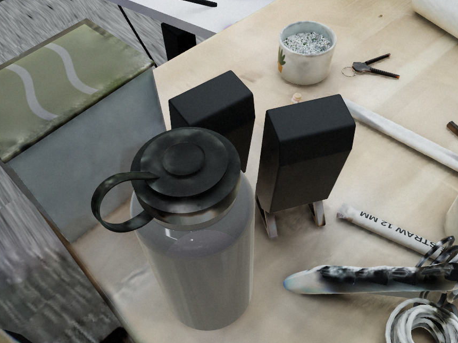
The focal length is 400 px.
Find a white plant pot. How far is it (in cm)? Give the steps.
Location: (297, 42)
Opposite edges: (304, 84), (309, 20)
Size in the image = sqrt((309 - 304)**2 + (84 - 20)**2) = 64 px
Actual size ~ 9.5 cm
Depth = focal length * actual size / size in the image = 400 * 9.5 / 64 = 59.4 cm
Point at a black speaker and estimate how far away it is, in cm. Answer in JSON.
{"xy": [301, 146], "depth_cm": 33.1}
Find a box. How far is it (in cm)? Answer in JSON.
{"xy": [61, 93], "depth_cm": 37.3}
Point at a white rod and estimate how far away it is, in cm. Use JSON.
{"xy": [441, 152], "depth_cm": 49.5}
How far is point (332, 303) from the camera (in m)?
0.41
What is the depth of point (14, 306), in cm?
144.1
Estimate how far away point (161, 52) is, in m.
2.16
